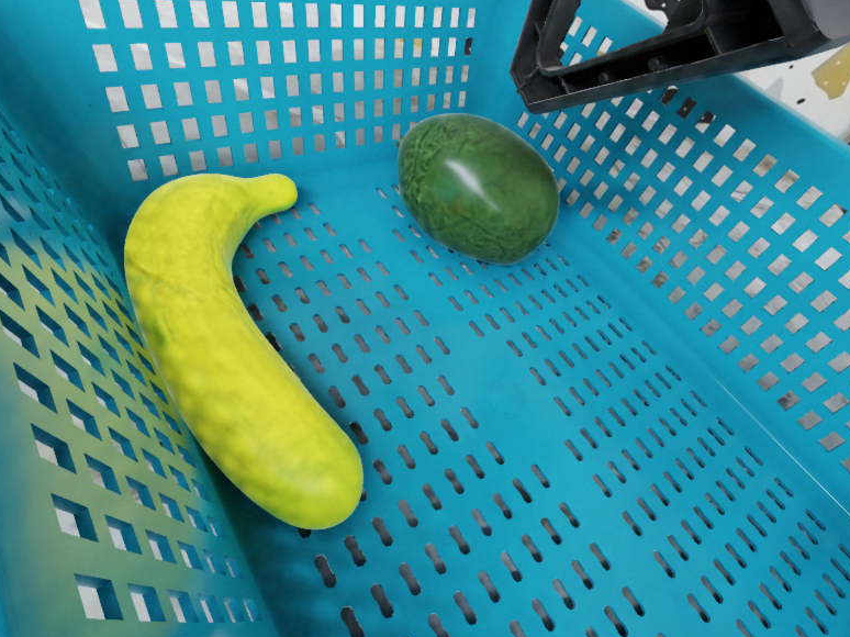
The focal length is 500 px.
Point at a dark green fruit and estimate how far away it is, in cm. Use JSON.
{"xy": [478, 202], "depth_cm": 20.3}
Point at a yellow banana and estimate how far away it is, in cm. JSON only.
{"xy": [220, 393], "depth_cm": 13.4}
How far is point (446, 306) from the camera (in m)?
0.213
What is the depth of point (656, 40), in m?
0.095
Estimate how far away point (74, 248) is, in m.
0.136
